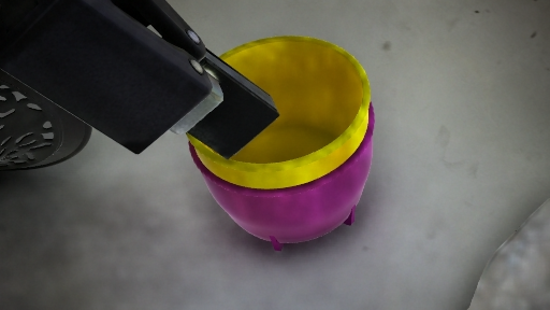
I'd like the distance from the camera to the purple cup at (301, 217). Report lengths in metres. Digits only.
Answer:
0.542
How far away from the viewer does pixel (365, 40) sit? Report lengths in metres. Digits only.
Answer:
0.628
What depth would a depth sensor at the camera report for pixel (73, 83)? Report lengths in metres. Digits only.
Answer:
0.428
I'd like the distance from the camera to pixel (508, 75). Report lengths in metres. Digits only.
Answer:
0.604
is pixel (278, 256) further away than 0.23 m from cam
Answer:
yes
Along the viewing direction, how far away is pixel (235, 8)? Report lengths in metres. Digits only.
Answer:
0.652
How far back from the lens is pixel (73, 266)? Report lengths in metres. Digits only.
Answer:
0.572
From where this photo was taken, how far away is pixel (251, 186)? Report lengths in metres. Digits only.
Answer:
0.533
